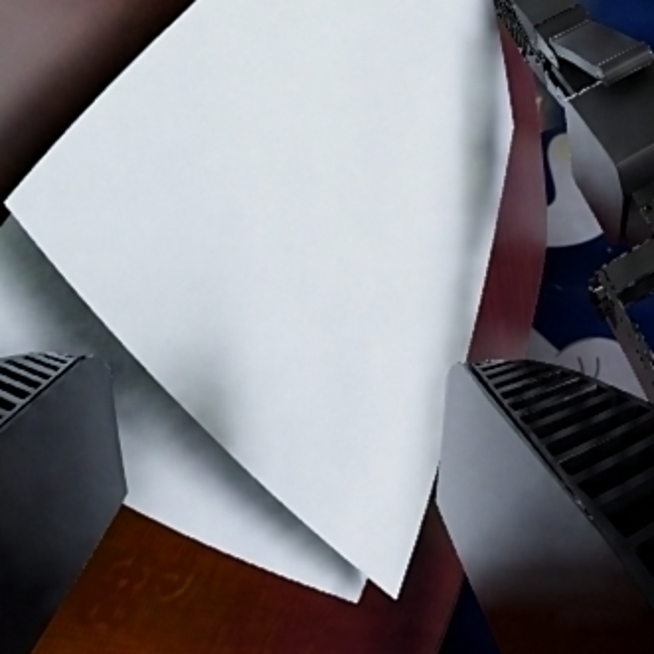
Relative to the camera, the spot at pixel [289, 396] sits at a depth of 12 centimetres.
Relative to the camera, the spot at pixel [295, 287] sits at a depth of 11 centimetres.
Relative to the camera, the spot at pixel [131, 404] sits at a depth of 10 centimetres.
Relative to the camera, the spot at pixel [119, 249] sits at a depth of 7 centimetres.
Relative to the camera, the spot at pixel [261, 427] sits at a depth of 11 centimetres.
